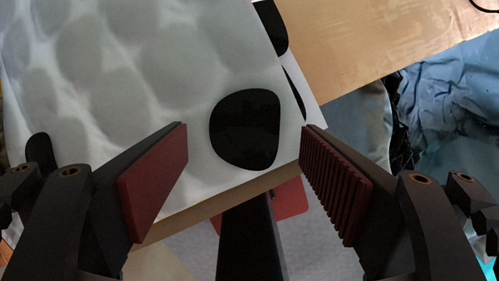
- Determine the displacement, expressed in the gripper frame, that brings the fingertips to the surface at (54, 75). Round it.
- left: 6 inches, up: 2 inches, forward: 1 inch
- Is the surface at (180, 196) beyond where the jaws end up after a 0.6 inches advance along their pointing direction? Answer yes or no.
- yes
- Should you shift left or right to be lined up with the surface at (99, 33)?
- left
